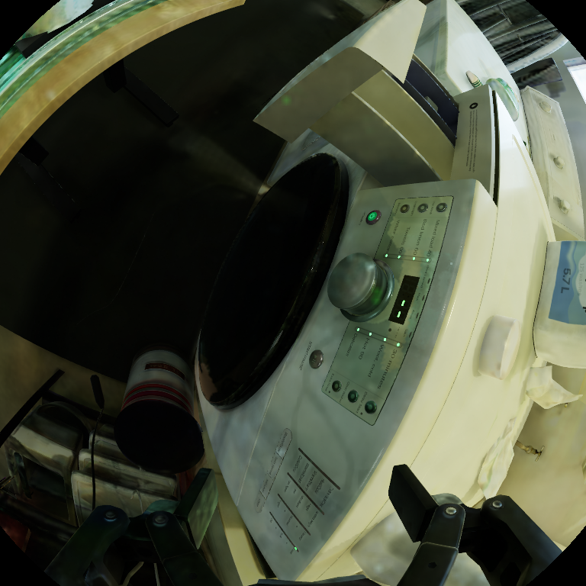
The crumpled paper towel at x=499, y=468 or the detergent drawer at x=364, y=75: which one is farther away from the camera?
the crumpled paper towel

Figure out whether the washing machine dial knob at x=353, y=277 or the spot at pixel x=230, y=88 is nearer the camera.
the washing machine dial knob at x=353, y=277

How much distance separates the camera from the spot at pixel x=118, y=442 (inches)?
~19.7 in

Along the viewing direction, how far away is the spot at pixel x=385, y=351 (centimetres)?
~18.5 cm

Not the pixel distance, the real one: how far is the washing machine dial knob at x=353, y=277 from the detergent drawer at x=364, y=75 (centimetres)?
~15.6 cm

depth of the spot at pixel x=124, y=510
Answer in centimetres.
~45.9 cm

